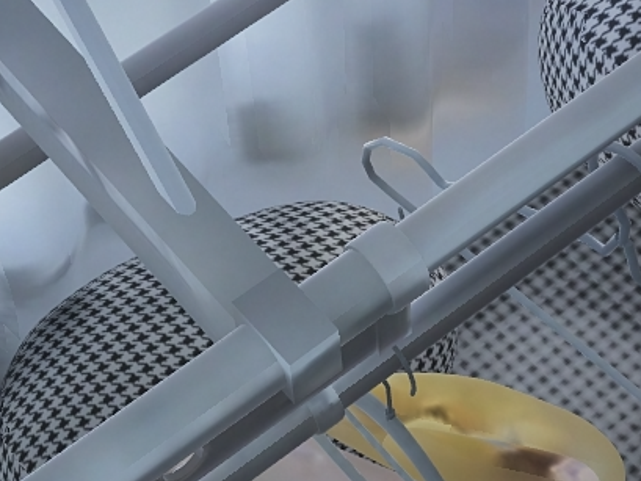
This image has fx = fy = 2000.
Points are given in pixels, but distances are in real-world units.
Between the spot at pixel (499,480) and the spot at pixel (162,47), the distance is 0.72 m.
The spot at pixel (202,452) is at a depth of 0.75 m.
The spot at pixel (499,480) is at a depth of 1.69 m.
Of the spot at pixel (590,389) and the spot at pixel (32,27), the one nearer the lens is the spot at pixel (32,27).
